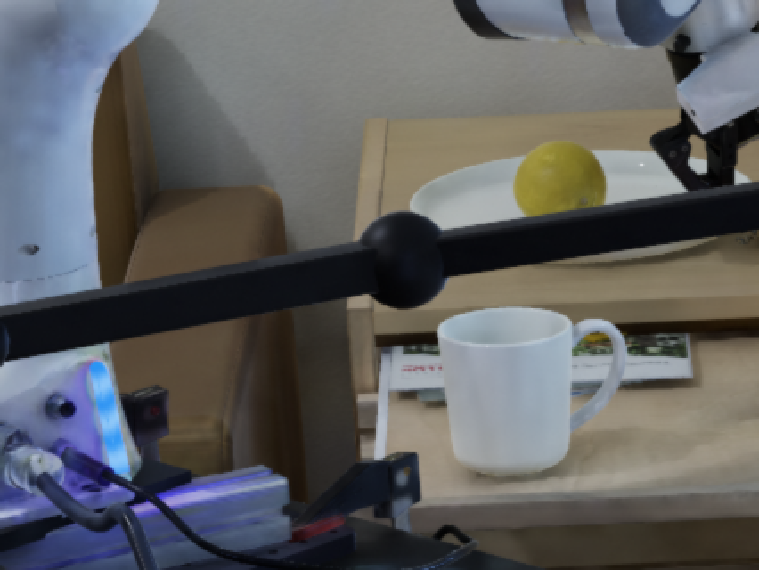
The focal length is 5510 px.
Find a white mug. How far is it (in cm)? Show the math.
Location: (499, 389)
Edge pixels: (447, 400), (621, 376)
Size in pixels = √((621 - 447)² + (400 - 376)²) = 176 px
Actual size ≈ 12.4 cm
Depth = focal length × actual size / size in pixels = 5510 × 12.4 / 176 = 388.2 cm
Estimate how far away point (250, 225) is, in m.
4.395
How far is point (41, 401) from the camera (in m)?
3.376
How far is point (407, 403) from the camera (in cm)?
392.7
